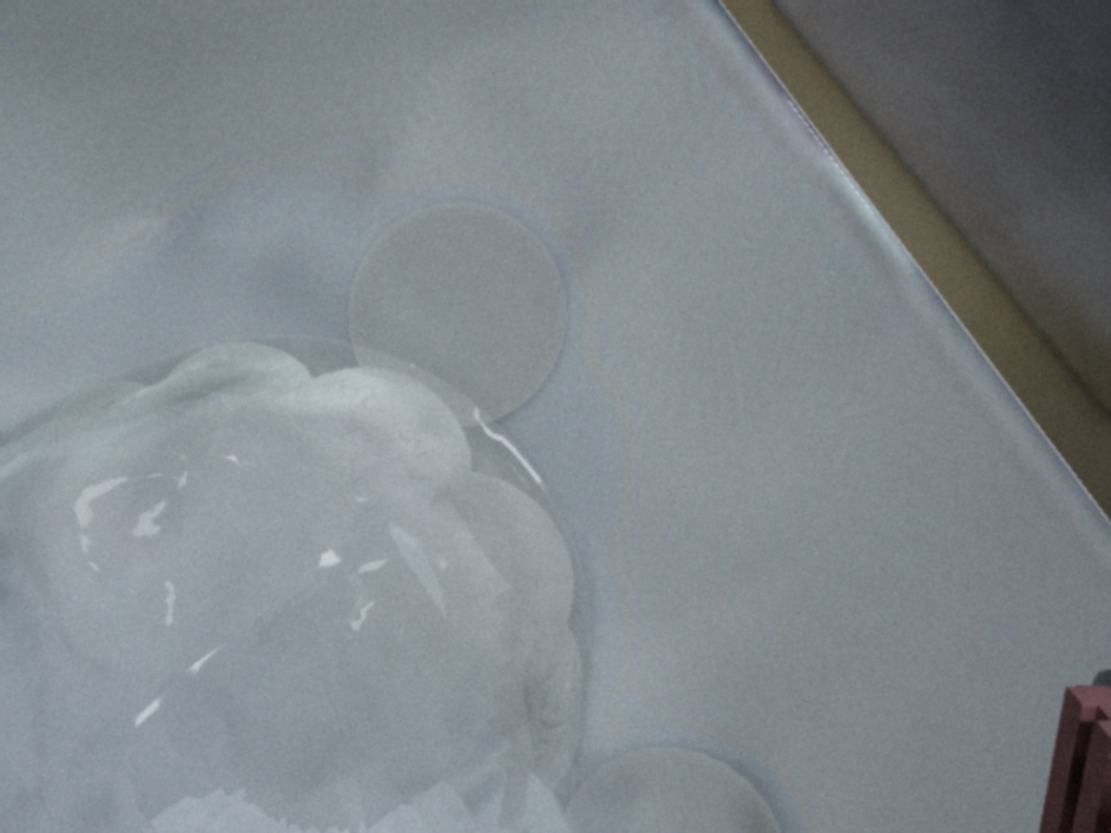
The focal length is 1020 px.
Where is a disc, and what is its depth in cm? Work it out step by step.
Pixel: (471, 259)
Endpoints: (371, 248), (561, 348)
Span in pixels = sqrt((561 - 371)^2 + (348 - 248)^2) = 215 px
Physical span ≈ 5.1 cm
Depth = focal length * physical span / span in pixels = 1020 * 5.1 / 215 = 24.2 cm
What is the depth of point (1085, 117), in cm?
50.2
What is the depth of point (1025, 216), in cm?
70.3
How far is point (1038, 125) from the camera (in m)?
0.56
